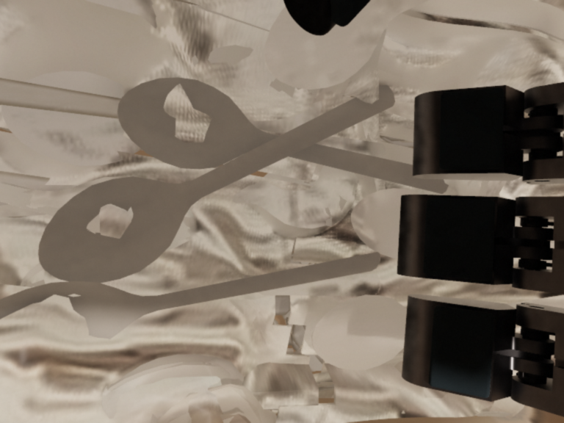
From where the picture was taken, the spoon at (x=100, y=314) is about 5 in away.
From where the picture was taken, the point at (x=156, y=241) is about 5 in away.
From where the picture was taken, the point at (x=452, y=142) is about 5 in away.
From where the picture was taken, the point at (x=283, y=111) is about 6 in away.
